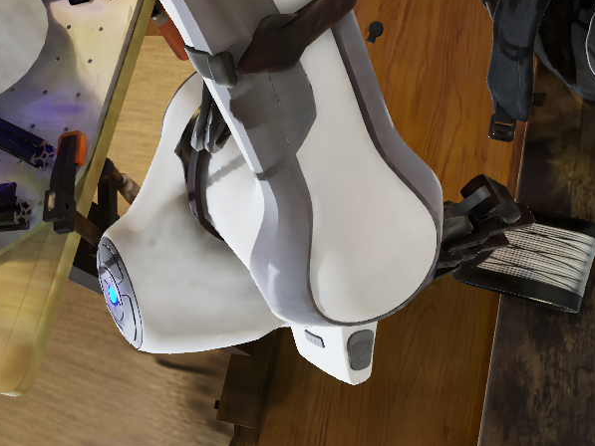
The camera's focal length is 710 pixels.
Depth estimate for pixel (594, 344), please.
Answer: 24.8 inches
Depth estimate for pixel (485, 42), please.
Answer: 64.4 inches
Depth estimate for pixel (355, 308), please.
Answer: 12.8 inches
Depth estimate for pixel (126, 389), please.
Answer: 60.7 inches
Depth estimate for pixel (140, 341), please.
Answer: 15.6 inches
Depth estimate for pixel (328, 417), please.
Answer: 56.0 inches
How distant is pixel (355, 308) from pixel (140, 341)?
Answer: 5.4 inches
Pixel (594, 344) and pixel (485, 42): distance?
Answer: 45.2 inches
